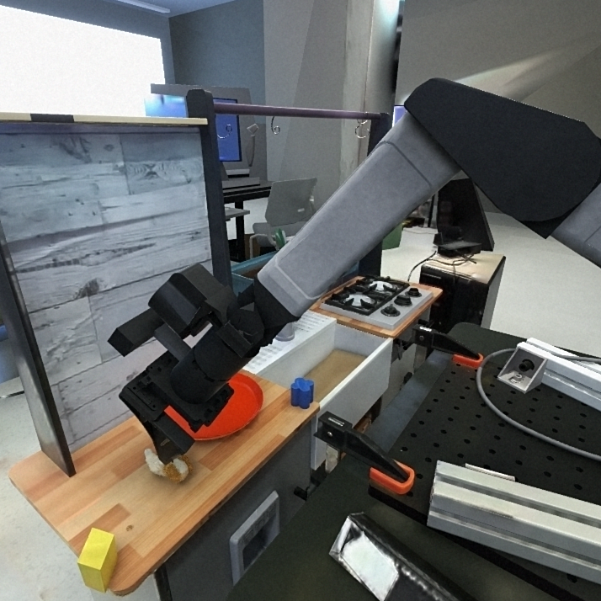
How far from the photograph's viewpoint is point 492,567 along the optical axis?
0.30m

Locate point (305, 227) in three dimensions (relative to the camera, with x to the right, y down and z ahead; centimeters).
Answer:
(0.4, -6.2, 33.0)

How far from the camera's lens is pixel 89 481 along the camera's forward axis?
541 millimetres

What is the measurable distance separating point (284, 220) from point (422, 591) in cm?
211.2

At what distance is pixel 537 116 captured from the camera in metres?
0.23

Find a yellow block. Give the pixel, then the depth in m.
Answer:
(102, 559), 0.402 m

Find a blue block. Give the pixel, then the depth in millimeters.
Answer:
(305, 396), 676 millimeters

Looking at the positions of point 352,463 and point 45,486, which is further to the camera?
point 45,486

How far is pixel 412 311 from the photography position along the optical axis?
1.07 m

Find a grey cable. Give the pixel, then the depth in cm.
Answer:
[545,438], 41.2 cm

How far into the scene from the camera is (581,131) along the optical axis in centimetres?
22.5

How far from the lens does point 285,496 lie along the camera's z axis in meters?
0.70

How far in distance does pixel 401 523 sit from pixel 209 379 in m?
0.24

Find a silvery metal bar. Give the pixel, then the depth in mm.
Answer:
(367, 546), 303 mm

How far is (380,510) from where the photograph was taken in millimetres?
351

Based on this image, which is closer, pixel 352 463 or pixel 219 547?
pixel 352 463

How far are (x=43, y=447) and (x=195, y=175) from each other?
19.19 inches

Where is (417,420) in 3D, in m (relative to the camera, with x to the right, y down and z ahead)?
(0.137, 0.140, 0.445)

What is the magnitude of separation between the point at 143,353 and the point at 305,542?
0.45 metres

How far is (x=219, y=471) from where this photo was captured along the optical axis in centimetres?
55.8
